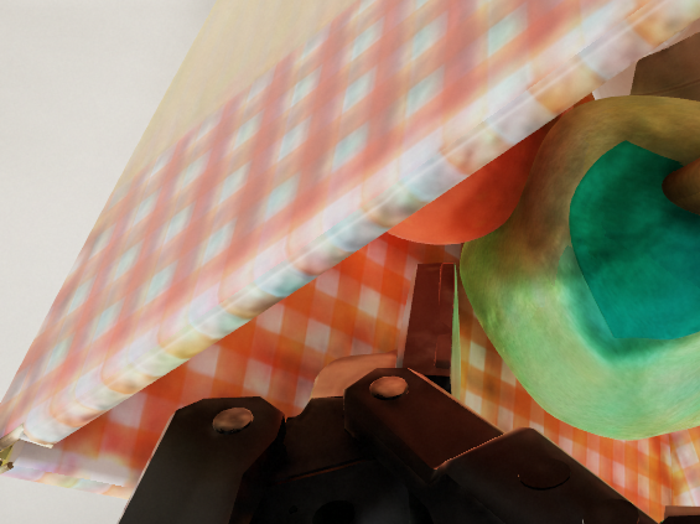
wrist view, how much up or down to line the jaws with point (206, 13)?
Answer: In the gripper frame, the vertical correction needed to align with point (206, 13) is 3.9 cm up.
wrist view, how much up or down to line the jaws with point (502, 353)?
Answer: In the gripper frame, the vertical correction needed to align with point (502, 353) is 2.0 cm down.
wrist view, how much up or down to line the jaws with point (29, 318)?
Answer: In the gripper frame, the vertical correction needed to align with point (29, 318) is 5.2 cm down.
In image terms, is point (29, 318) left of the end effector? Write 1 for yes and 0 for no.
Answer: 1
